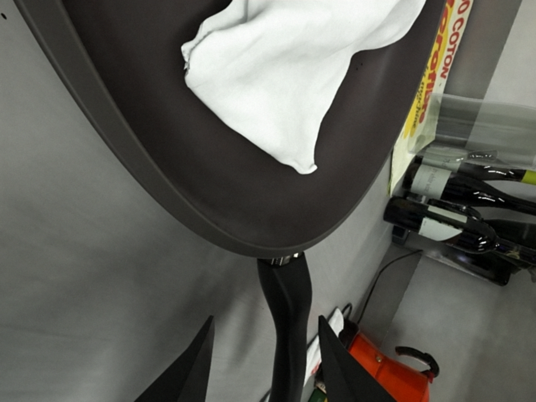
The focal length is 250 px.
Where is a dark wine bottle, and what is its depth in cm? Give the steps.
Position in the image: (408, 213)
Opposite edges: (456, 247), (466, 216)
Size in pixels = √((466 − 456)² + (247 − 216)²) = 33 px
True size ≈ 7.2 cm
Distance = focal length × true size / size in pixels = 250 × 7.2 / 33 = 54.5 cm
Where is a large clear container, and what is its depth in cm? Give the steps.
Position in the image: (477, 141)
Opposite edges: (470, 163), (479, 99)
Size in pixels = √((479 − 470)² + (163 − 99)²) = 65 px
True size ≈ 12.0 cm
Distance = focal length × true size / size in pixels = 250 × 12.0 / 65 = 46.2 cm
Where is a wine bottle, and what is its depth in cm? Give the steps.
Position in the image: (459, 183)
Opposite edges: (467, 206), (474, 177)
Size in pixels = √((474 − 467)² + (206 − 177)²) = 30 px
True size ≈ 7.1 cm
Distance = focal length × true size / size in pixels = 250 × 7.1 / 30 = 59.2 cm
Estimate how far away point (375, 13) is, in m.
0.122
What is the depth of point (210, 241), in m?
0.095
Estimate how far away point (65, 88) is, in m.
0.093
